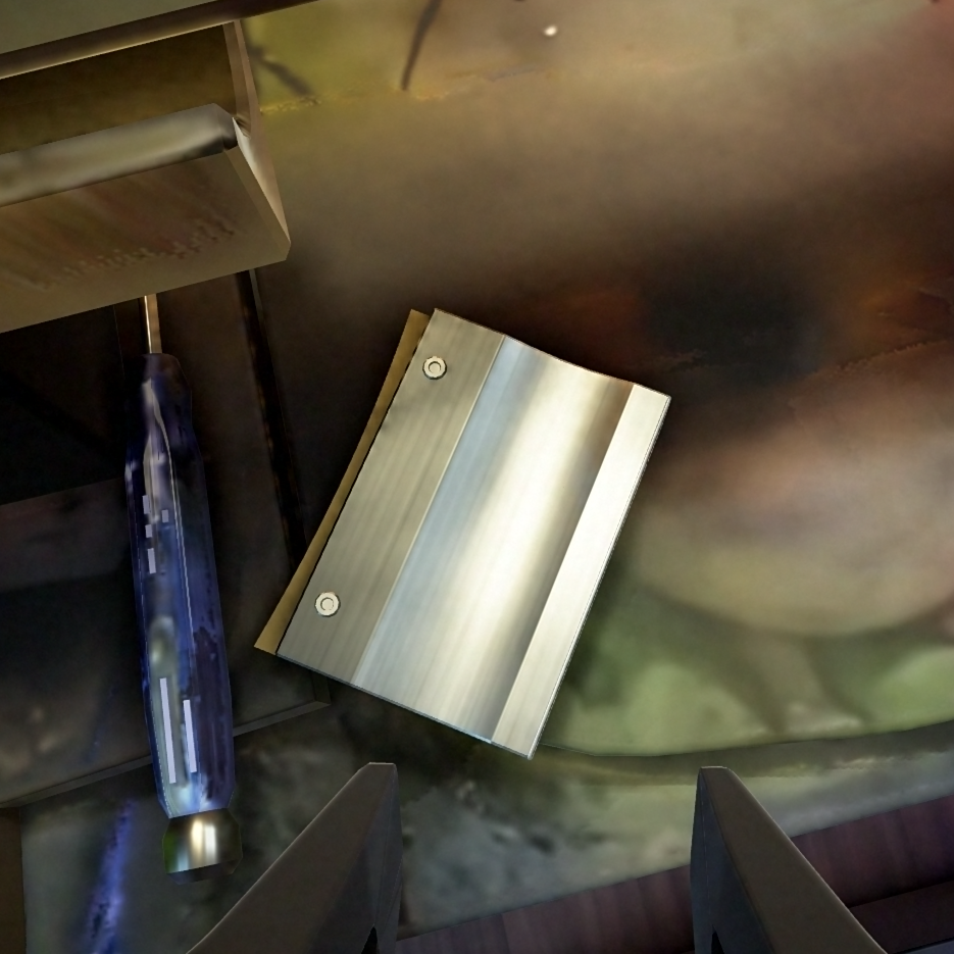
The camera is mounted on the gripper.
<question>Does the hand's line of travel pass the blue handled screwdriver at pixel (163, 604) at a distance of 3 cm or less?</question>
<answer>no</answer>
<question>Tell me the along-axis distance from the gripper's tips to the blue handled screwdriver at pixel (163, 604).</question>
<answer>6.6 cm</answer>
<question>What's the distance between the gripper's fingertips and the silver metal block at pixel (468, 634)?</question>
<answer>7.0 cm</answer>
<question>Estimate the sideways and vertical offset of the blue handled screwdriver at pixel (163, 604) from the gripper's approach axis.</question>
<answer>left: 6.3 cm, down: 2.1 cm</answer>
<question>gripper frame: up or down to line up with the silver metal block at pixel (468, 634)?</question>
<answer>down</answer>
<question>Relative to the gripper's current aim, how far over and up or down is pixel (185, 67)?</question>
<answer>left: 4.3 cm, up: 6.2 cm</answer>
